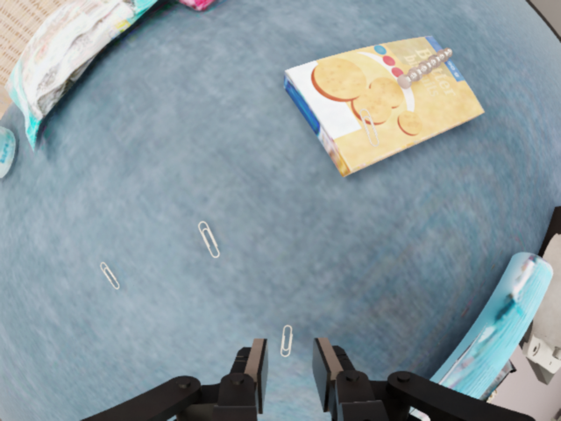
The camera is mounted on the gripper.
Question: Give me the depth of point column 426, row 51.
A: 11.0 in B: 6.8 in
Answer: B: 6.8 in

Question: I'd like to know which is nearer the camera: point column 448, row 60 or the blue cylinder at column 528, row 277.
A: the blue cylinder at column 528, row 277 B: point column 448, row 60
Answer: A: the blue cylinder at column 528, row 277

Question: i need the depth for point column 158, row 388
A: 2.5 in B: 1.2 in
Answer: A: 2.5 in

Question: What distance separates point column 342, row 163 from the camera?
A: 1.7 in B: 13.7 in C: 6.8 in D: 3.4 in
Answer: C: 6.8 in

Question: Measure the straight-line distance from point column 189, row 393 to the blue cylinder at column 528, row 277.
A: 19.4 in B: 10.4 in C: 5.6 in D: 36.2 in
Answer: B: 10.4 in

